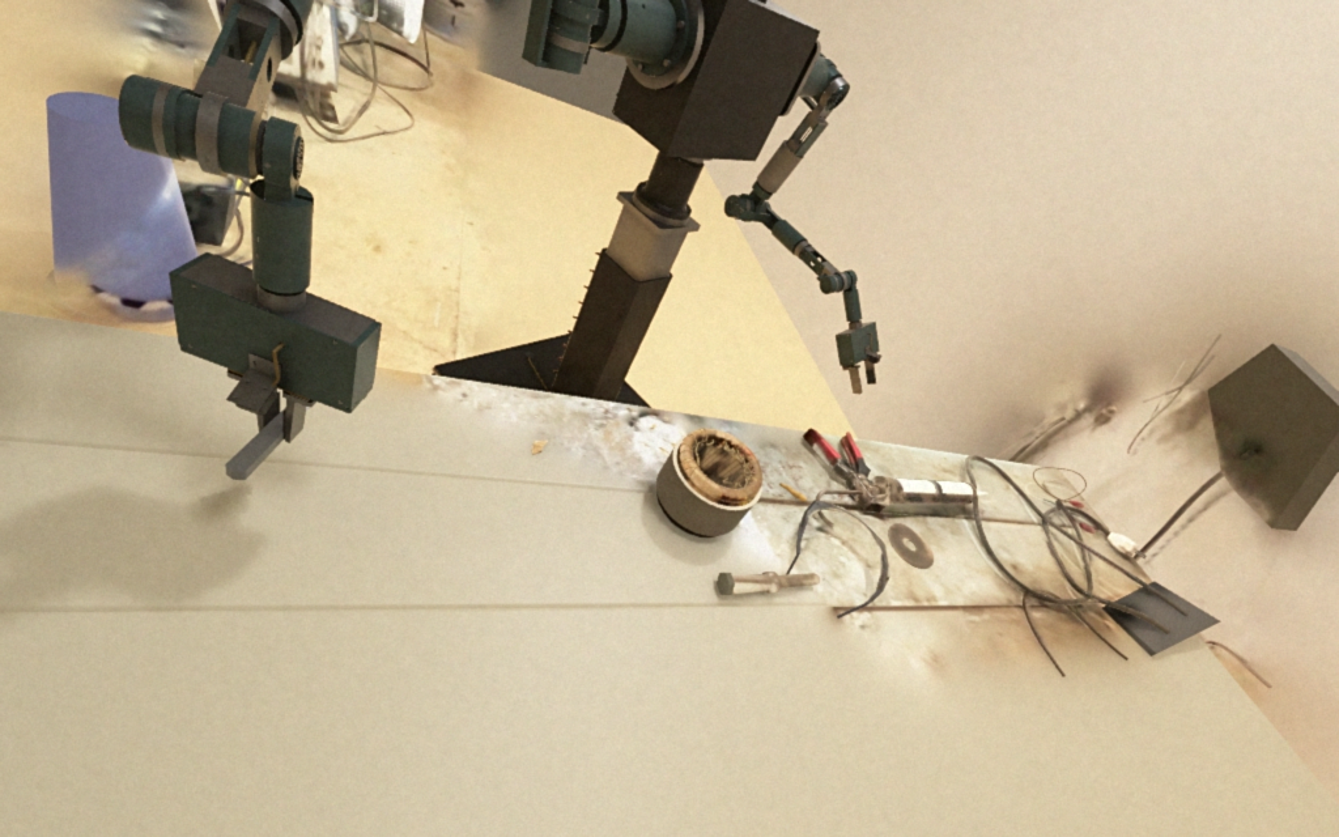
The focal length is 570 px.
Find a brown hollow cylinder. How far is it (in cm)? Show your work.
Position in the image: (680, 493)
Edges: (679, 528), (738, 439)
Size in pixels = √((738 − 679)² + (528 − 439)²) = 107 px
Actual size ≈ 15.7 cm
Distance from the camera = focal length × actual size ÷ size in pixels = 570 × 15.7 ÷ 107 = 83.6 cm
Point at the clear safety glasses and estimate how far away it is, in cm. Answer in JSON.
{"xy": [876, 556], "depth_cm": 91.9}
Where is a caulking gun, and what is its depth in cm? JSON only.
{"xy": [897, 488], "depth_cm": 101.7}
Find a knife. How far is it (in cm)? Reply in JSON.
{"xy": [247, 464], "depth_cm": 53.6}
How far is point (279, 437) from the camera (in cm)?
57.1
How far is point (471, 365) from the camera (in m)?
1.697
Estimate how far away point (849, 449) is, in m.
1.122
